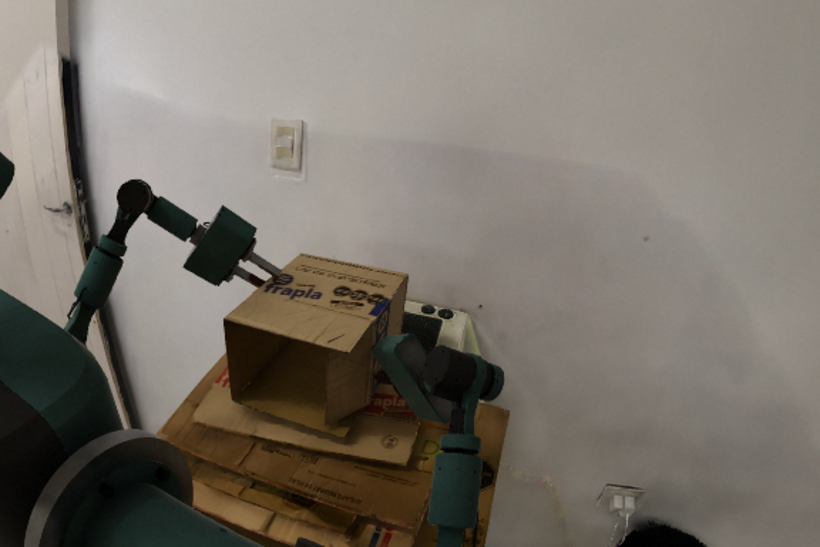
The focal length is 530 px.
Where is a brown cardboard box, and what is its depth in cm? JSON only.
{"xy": [296, 332], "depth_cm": 80.2}
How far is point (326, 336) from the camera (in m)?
0.796
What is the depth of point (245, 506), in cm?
78.8
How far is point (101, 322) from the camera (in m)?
1.499
